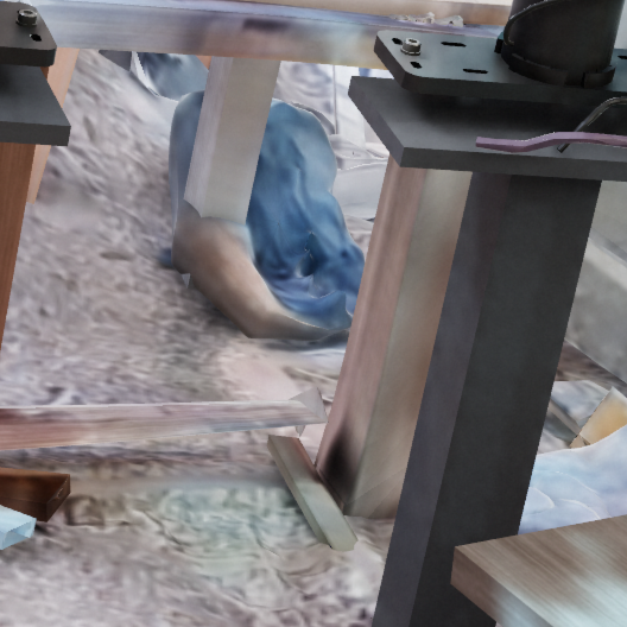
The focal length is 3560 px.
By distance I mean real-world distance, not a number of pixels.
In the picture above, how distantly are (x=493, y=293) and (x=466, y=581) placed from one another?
178 millimetres

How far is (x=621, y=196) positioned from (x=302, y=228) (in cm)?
23.8

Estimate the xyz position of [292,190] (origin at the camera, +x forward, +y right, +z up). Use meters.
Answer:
(2.658, -0.016, 0.092)

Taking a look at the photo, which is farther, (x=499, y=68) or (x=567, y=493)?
(x=567, y=493)

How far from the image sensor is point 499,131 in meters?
2.010

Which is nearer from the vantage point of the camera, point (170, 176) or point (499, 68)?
point (499, 68)

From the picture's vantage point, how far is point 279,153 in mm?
2668

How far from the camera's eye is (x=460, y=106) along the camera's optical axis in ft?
6.675

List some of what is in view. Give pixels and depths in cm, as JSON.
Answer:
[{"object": "short wooden plank", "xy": [331, 517], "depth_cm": 232.4}]

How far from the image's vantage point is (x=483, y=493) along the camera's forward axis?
210.5 cm

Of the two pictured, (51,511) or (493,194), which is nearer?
(493,194)

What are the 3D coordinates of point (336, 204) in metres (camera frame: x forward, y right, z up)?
(2.660, 0.017, 0.081)

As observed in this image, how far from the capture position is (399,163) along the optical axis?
1.965 m

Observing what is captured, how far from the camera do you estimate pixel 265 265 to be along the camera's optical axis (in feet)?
8.559

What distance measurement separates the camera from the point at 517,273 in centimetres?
204.4

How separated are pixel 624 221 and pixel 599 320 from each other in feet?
0.251

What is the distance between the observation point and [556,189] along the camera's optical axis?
79.76 inches

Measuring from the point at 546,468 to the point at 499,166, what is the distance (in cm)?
46.5
